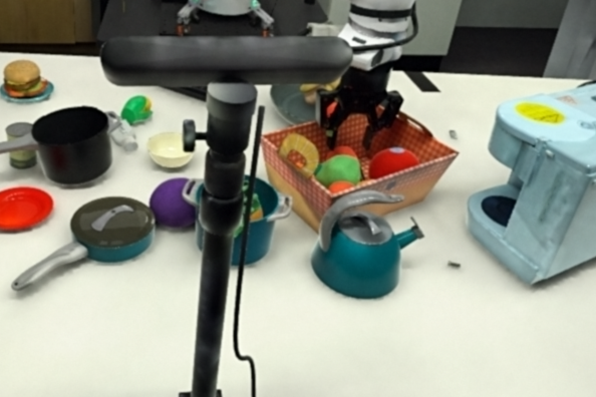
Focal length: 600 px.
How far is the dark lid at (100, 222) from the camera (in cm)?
79.3
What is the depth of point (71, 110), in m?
0.964
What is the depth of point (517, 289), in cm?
83.3
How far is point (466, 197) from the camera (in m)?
1.017
